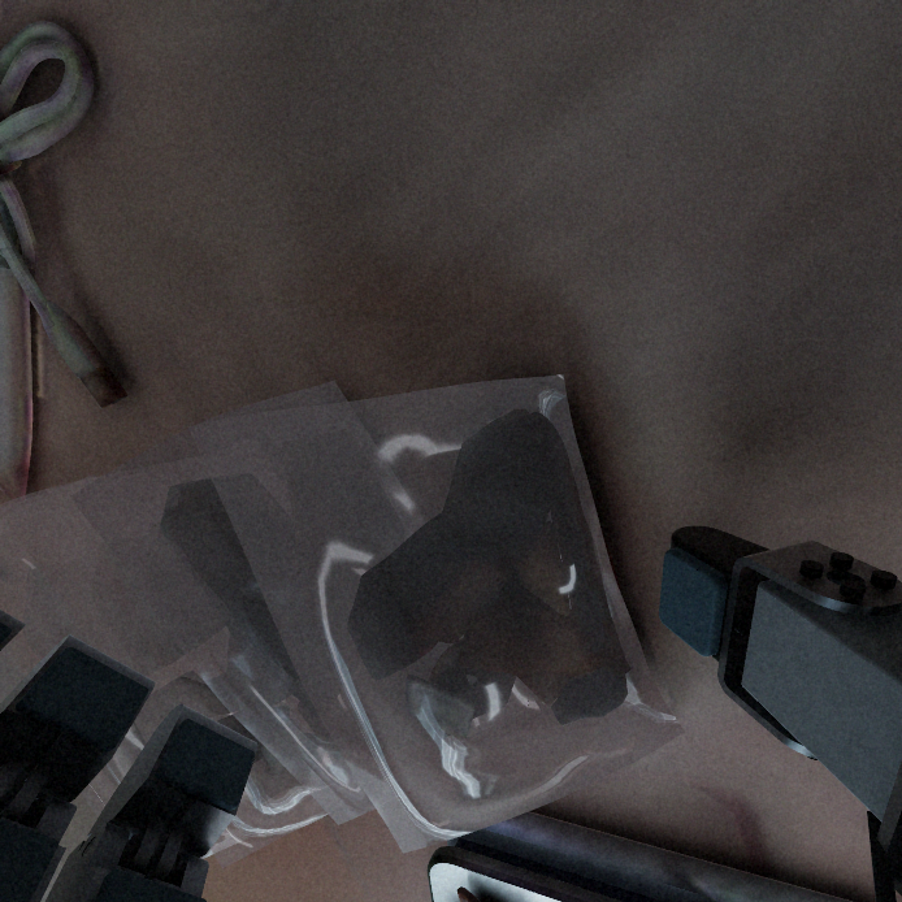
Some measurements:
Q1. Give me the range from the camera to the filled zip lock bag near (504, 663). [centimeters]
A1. 14.2 cm

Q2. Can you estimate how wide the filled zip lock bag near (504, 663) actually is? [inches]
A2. 4.0 in

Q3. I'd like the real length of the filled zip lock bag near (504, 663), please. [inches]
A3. 5.7 in

